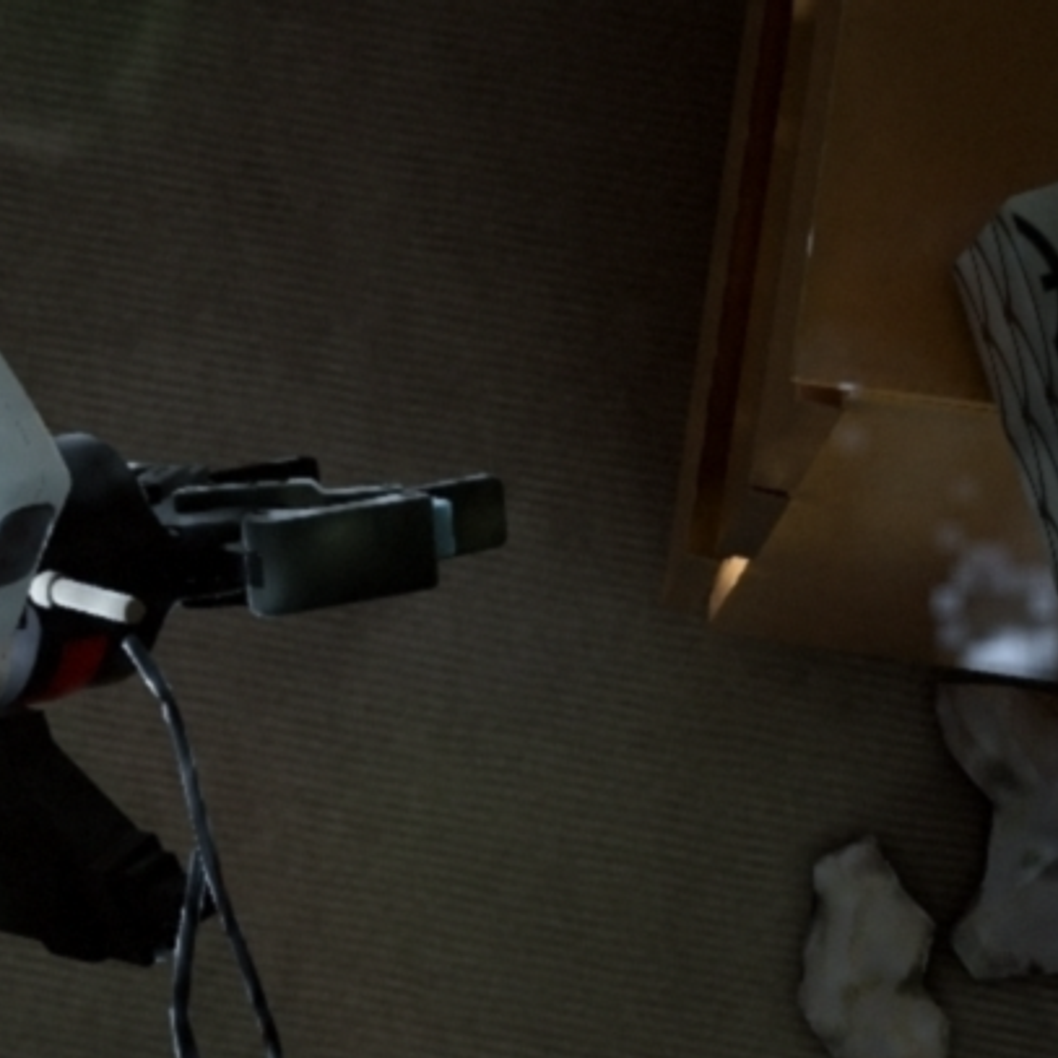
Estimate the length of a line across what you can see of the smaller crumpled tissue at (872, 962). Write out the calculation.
Real size ≈ 6.1 cm
Endpoints: (800, 973), (927, 955)
Apparent size = √((927 - 800)² + (973 - 955)²) = 128 px
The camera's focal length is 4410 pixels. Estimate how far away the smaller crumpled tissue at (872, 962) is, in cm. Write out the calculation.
Depth = focal length × real size / apparent size = 4410 × 6.1 / 128 = 210.2 cm
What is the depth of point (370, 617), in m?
2.158
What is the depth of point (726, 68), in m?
2.174
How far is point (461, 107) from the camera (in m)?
2.180
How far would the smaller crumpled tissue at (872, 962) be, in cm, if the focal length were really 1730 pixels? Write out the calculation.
Depth = focal length × real size / apparent size = 1730 × 6.1 / 128 = 82.4 cm
